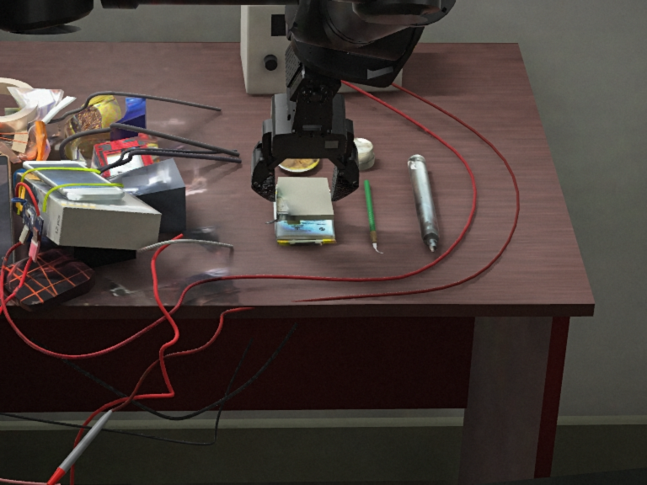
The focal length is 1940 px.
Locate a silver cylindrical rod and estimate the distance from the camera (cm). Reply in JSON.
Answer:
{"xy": [419, 173], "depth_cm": 228.9}

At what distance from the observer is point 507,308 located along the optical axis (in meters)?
2.114

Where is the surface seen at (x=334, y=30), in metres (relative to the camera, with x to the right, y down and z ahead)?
(0.010, -0.205, 1.875)

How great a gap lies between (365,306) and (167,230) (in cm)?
25.7

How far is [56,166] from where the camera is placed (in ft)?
7.171

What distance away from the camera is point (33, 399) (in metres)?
2.870

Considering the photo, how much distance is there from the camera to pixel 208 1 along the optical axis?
5.329 feet

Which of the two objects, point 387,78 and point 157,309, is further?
point 157,309

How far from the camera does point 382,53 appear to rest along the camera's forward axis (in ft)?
6.311

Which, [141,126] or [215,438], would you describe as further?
[141,126]

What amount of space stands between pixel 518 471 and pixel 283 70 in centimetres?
58.8

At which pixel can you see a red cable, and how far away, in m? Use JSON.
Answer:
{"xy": [382, 279], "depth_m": 2.132}

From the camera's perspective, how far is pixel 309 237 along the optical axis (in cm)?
219.0

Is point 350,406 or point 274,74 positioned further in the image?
point 350,406

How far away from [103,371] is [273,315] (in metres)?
0.801

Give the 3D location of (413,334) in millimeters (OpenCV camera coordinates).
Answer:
(131, 135, 2842)

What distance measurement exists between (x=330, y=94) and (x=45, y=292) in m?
0.380

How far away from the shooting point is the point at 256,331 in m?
2.824

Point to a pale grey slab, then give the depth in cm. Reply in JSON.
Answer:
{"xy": [297, 194], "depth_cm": 221.8}

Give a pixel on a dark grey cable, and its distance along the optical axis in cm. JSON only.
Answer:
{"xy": [178, 140], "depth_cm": 229.8}

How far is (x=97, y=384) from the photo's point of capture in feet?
9.387
